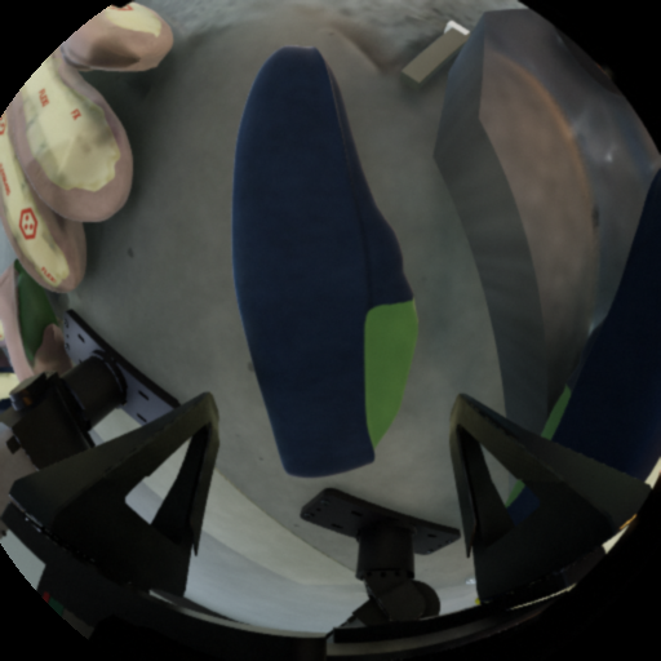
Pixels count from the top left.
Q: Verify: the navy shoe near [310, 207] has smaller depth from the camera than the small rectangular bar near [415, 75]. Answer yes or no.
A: yes
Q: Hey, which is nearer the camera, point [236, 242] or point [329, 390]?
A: point [236, 242]
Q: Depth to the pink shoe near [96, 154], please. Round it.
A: 12 cm
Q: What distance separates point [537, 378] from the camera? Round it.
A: 12 cm
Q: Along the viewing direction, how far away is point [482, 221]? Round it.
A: 12 cm
